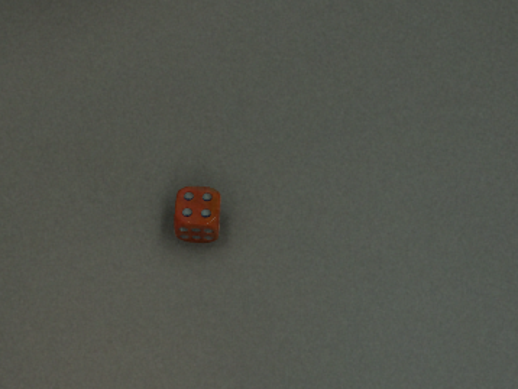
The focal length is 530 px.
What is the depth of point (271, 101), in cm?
17.4
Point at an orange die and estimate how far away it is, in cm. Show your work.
Location: (191, 201)
Endpoints: (197, 186), (197, 242)
Apparent size = 242 - 186 = 56 px
True size: about 1.5 cm
Distance = focal length * true size / apparent size = 530 * 1.5 / 56 = 14.2 cm
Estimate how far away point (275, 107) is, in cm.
17.2
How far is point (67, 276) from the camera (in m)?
0.14
